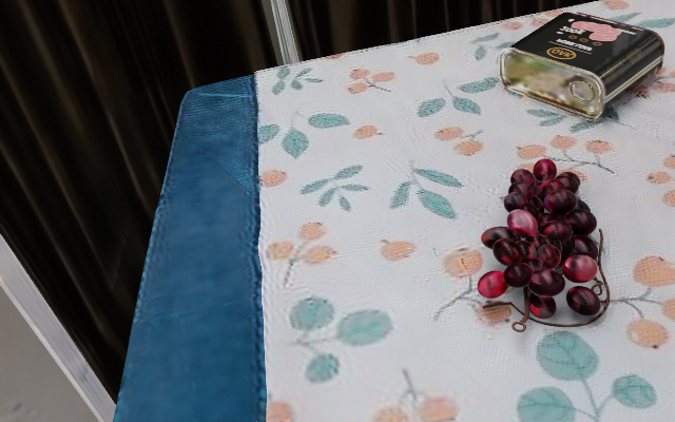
[INFO] farther from lens, the point at (529, 101) or the point at (90, 101): The point at (90, 101)
[INFO] the point at (655, 59)–the point at (38, 203) distance: 75cm
[INFO] proximity winner the black meat can at (562, 48) vs the point at (499, 246): The point at (499, 246)
[INFO] further back: the point at (647, 299) or the point at (314, 42): The point at (314, 42)
